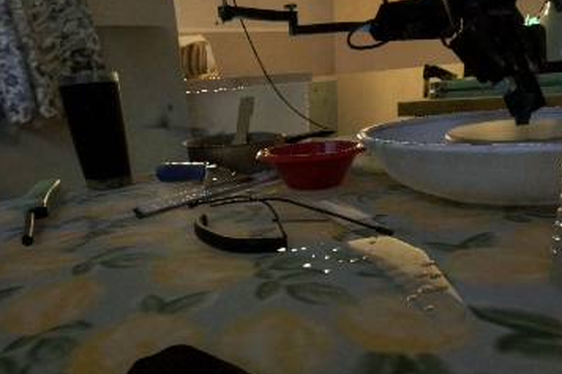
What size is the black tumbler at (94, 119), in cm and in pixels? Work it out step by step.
Actual size ≈ 17.0 cm
Opposite edges: (85, 72), (109, 190)
Size in pixels = √((109 - 85)² + (190 - 72)²) = 120 px
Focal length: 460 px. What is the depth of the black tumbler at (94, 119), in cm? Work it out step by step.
Distance = focal length · actual size / size in pixels = 460 · 17.0 / 120 = 65.2 cm
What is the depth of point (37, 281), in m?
0.376
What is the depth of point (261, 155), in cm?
59.1
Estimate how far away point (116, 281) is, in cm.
36.0
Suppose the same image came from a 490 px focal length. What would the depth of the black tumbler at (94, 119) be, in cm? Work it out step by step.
Distance = focal length · actual size / size in pixels = 490 · 17.0 / 120 = 69.4 cm
